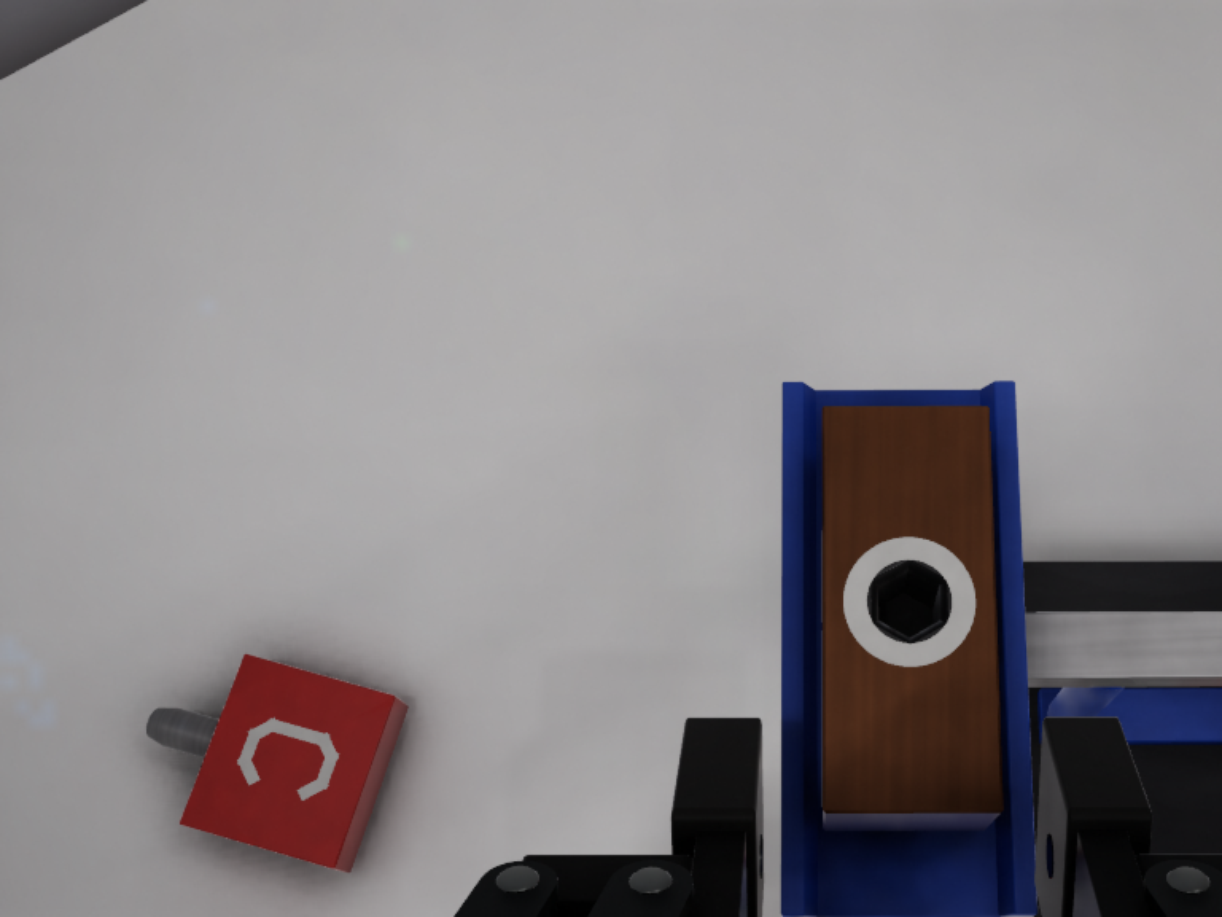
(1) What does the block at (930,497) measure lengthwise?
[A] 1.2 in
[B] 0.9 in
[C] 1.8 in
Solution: C
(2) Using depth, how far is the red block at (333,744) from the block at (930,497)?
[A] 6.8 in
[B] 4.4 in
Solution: B
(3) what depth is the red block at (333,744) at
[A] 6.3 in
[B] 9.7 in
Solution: B
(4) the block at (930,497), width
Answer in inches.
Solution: 0.7 in
